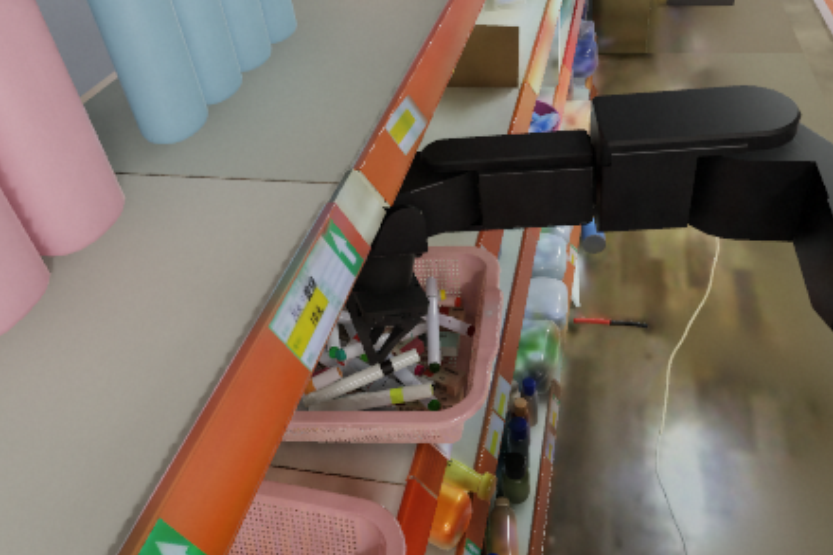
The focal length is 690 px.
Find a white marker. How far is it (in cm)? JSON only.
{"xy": [336, 391], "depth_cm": 73.1}
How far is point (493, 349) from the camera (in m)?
0.69
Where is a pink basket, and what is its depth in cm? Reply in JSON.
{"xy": [373, 533], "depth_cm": 58.7}
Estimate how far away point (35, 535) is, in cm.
29.0
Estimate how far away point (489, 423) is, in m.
1.19
